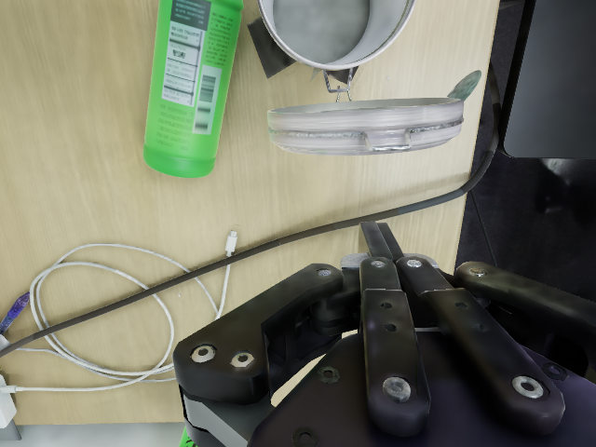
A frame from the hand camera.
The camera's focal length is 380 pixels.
Tell me if the white cable at 14,390 is farther away than the green tea bottle at 210,47. Return a boolean.
Answer: True
is the black cable at 322,230 further away than 500 mm from cam
Return a boolean.
Answer: False
Tell me: the surface at 274,429 or the purple pen at 23,302, which is nearer the camera?
Answer: The surface at 274,429.
Say the depth of the surface at 342,314.
Answer: Approximately 124 mm.
